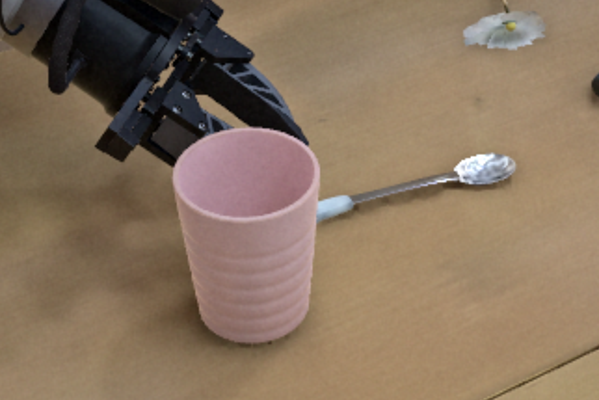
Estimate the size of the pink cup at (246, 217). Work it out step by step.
Physical span ≈ 12.2 cm
Edge pixels: (246, 128), (246, 342)
Apparent span = 342 - 128 = 214 px
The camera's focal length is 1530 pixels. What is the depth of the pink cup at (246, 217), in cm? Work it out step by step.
Distance = focal length · physical span / apparent span = 1530 · 12.2 / 214 = 87.2 cm
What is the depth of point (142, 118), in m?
0.89
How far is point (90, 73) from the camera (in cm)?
89.0
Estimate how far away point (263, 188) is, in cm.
88.6
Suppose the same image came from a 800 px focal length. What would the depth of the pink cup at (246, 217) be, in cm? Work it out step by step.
Distance = focal length · physical span / apparent span = 800 · 12.2 / 214 = 45.6 cm
